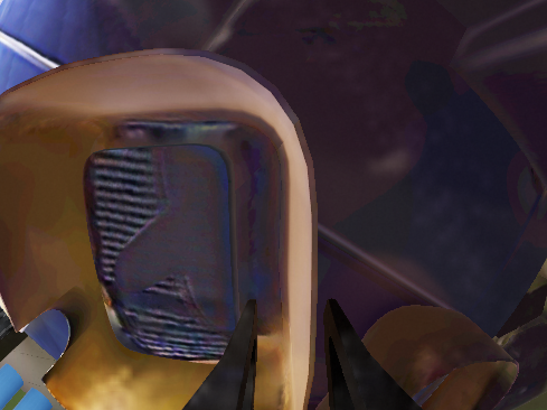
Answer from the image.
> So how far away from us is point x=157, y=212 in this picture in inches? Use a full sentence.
From the lens, point x=157, y=212 is about 5.5 inches away.
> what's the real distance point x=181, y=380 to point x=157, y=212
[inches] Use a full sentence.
The distance of point x=181, y=380 from point x=157, y=212 is about 4.9 inches.
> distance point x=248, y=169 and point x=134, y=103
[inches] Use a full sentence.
Point x=248, y=169 and point x=134, y=103 sit about 3.0 inches from each other.
